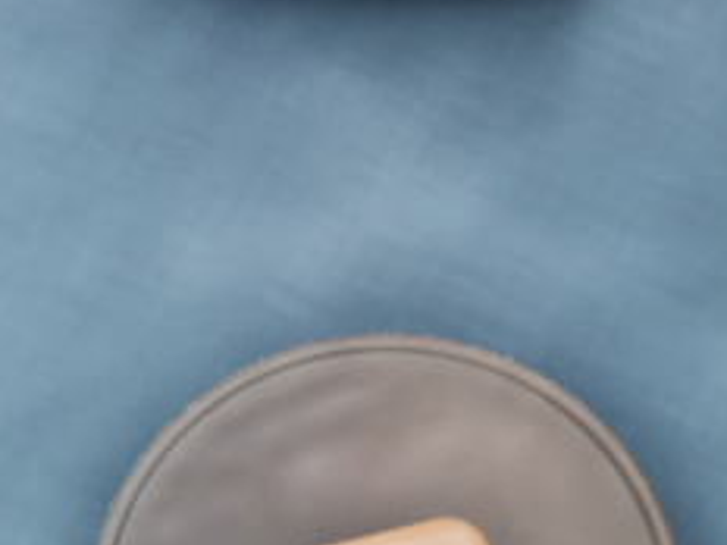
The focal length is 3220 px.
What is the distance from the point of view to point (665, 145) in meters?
0.344

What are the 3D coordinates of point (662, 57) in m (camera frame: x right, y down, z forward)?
(0.032, -0.023, 0.347)

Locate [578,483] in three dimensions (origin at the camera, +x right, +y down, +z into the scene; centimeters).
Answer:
(2.1, 2.1, 31.6)

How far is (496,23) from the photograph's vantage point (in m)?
0.350

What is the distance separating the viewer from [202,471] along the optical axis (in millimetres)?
318

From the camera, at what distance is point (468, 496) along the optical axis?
315 millimetres

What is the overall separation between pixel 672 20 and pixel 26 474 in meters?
0.085

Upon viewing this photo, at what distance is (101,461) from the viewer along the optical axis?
13.09 inches

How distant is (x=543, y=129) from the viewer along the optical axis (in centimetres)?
34.5

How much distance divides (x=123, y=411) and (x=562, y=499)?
49 mm

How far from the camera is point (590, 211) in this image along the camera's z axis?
34.1cm

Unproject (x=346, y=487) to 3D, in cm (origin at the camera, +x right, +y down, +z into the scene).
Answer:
(-0.2, 2.1, 31.6)

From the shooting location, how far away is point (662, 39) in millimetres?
348

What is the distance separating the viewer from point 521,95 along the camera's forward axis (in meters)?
0.346

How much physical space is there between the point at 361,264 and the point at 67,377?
0.033 m
